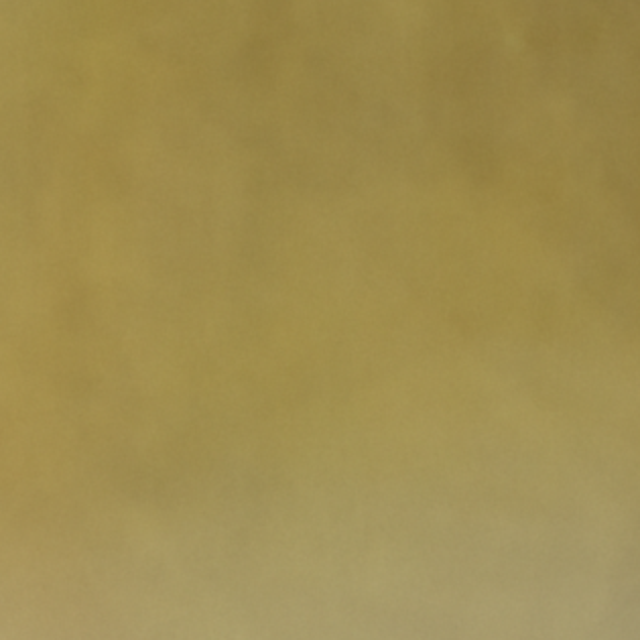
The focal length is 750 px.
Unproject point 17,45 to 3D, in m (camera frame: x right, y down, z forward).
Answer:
(-0.033, -0.029, 0.072)

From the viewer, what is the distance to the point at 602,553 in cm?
5.1

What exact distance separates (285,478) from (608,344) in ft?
0.095

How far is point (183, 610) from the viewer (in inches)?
2.82

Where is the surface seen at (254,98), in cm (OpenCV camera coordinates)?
(-0.5, -1.8, 5.9)

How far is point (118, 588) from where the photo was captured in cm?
7.6

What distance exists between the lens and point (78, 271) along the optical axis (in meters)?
0.072

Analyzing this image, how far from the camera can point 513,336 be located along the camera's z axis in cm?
5.2

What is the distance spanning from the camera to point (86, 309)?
72 mm

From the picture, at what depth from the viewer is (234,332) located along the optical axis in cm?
6.3

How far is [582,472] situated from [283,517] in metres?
0.026

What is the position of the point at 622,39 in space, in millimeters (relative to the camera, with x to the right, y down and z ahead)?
(21, -18, 45)

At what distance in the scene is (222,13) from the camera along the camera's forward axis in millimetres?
59

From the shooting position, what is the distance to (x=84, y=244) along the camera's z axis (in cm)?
7.1

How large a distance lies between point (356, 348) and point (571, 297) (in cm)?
1.7
